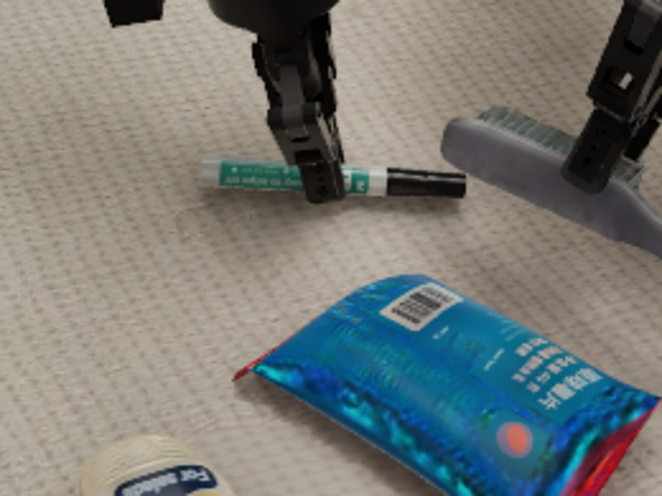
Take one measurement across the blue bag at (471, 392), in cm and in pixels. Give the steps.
Real span ≈ 15.9 cm
Edge pixels: (329, 307), (610, 475)
Apparent span = √((610 − 329)² + (475 − 307)²) = 327 px
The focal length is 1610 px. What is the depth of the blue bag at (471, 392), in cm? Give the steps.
Depth = focal length × real span / apparent span = 1610 × 15.9 / 327 = 78.3 cm
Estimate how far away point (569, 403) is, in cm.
74.5
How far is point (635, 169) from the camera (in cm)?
79.4
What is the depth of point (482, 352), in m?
0.77
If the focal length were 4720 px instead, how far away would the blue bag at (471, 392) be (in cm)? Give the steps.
Depth = focal length × real span / apparent span = 4720 × 15.9 / 327 = 229.5 cm
